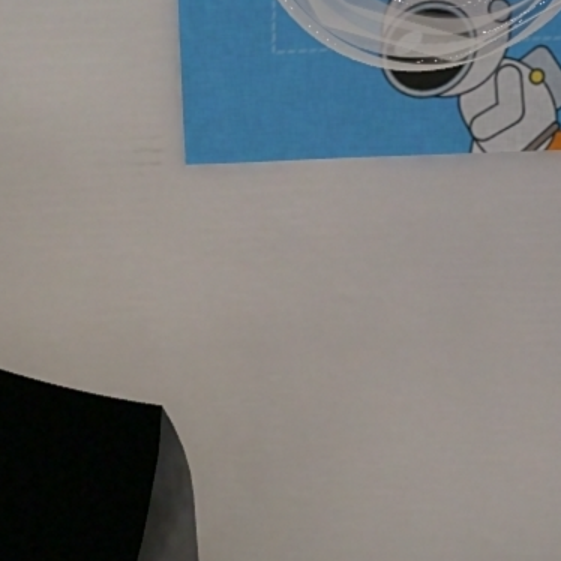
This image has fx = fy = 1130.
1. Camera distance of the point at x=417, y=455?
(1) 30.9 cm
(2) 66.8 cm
(1) 30.9 cm
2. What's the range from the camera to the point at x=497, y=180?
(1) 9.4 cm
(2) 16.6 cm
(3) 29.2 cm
(3) 29.2 cm
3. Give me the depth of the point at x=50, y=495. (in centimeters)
1.9 cm
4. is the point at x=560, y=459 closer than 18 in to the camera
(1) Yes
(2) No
(1) Yes
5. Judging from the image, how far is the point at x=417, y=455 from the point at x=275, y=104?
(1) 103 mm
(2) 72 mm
(1) 103 mm
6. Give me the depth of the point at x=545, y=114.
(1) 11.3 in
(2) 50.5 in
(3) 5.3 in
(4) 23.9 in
(1) 11.3 in
